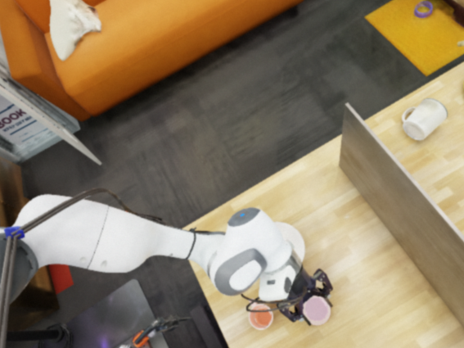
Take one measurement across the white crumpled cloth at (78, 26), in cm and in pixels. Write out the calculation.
True size: about 28.6 cm
Opposite edges: (49, 26), (101, 26)
Size in pixels = 101 - 49 = 52 px
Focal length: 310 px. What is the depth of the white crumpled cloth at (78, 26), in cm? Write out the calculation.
Depth = focal length * true size / size in pixels = 310 * 28.6 / 52 = 170.5 cm
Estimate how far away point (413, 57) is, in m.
1.866
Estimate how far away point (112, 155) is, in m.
2.045
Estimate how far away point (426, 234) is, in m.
0.664
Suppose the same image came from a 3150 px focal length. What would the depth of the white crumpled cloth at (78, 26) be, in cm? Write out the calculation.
Depth = focal length * true size / size in pixels = 3150 * 28.6 / 52 = 1732.5 cm
